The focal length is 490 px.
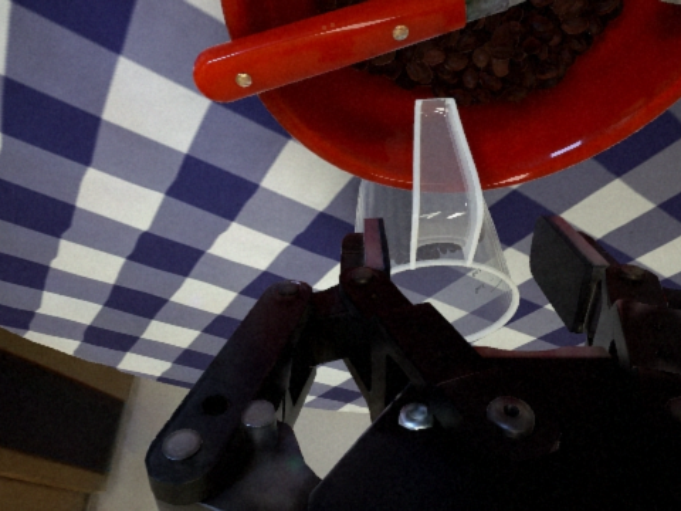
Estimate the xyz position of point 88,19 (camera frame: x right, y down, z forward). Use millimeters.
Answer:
(-107, -100, 207)

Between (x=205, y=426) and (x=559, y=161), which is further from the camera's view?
(x=559, y=161)

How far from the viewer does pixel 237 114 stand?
0.811 ft

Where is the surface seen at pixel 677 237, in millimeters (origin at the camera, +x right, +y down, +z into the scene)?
(228, -12, 331)

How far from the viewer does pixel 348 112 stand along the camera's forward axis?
204 millimetres

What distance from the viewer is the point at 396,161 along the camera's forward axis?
8.16 inches

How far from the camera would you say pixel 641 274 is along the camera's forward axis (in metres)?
0.12

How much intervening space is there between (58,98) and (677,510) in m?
0.28

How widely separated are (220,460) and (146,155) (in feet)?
0.76

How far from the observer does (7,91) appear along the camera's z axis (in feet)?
0.78

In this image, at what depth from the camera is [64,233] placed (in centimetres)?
32.6

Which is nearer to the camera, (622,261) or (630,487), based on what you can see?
(630,487)

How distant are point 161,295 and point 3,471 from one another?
69.5 cm

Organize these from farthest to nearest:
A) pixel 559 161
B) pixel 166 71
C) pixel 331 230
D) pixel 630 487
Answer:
1. pixel 331 230
2. pixel 166 71
3. pixel 559 161
4. pixel 630 487

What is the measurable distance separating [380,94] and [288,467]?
173 millimetres

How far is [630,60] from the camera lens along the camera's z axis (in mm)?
184

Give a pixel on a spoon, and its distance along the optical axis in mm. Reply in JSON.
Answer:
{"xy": [295, 58], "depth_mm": 151}

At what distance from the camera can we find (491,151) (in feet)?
0.69
